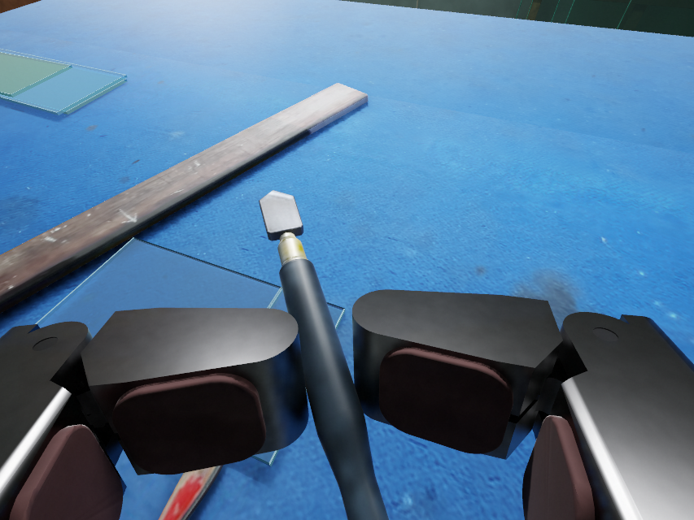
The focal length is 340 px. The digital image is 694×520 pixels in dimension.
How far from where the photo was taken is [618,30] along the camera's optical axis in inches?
29.91

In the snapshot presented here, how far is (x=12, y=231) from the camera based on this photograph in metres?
0.406

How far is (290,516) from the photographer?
0.229 meters

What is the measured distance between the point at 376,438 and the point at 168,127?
1.787 feet

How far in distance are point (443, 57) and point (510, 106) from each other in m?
0.218

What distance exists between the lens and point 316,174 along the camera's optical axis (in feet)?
1.512

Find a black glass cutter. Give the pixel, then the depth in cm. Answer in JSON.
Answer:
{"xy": [328, 354], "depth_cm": 10.2}

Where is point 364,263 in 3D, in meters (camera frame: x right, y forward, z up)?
(0.018, 0.363, -0.004)

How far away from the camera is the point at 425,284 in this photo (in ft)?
1.128

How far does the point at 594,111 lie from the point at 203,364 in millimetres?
686

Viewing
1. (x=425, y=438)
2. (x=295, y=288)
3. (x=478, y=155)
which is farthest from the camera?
(x=478, y=155)

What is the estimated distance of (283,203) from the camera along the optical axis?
5.93 inches

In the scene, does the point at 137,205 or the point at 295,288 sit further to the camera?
the point at 137,205

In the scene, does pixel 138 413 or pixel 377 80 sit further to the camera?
pixel 377 80

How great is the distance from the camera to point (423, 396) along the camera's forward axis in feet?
0.280

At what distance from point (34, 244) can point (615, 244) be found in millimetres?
630

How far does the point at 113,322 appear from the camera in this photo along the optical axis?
0.092m

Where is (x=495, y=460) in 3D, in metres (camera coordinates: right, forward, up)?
(0.107, 0.247, -0.145)
